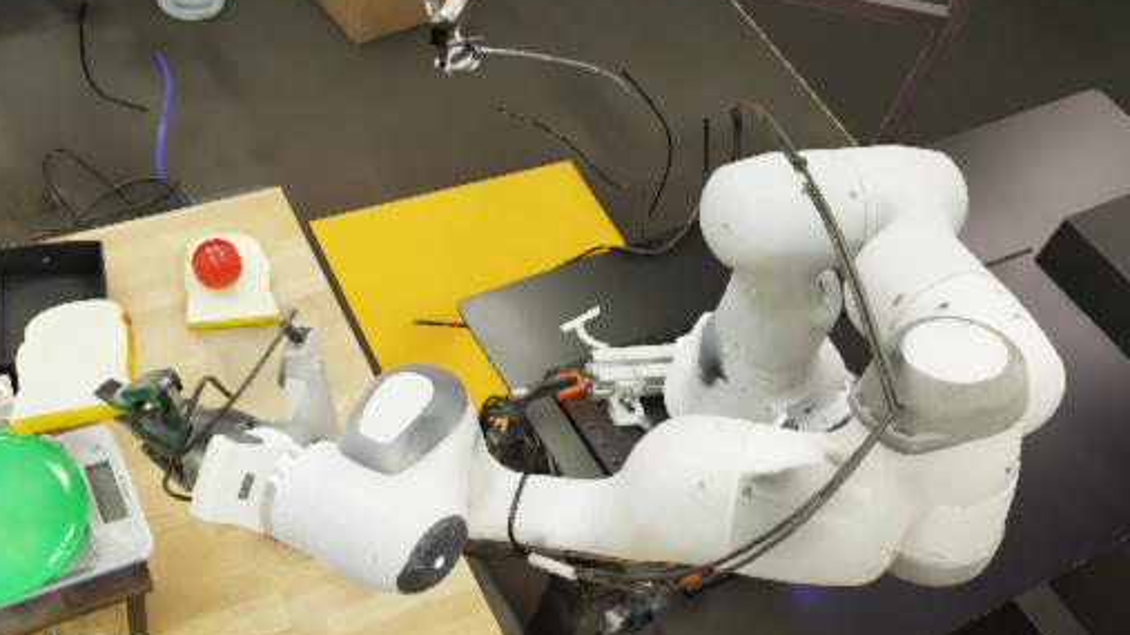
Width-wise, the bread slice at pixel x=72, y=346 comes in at 104 millimeters.
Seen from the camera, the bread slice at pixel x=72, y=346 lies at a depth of 1213 millimeters.
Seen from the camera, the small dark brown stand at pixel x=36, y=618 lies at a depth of 1173 millimeters.
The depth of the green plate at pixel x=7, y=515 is 1191 millimeters.
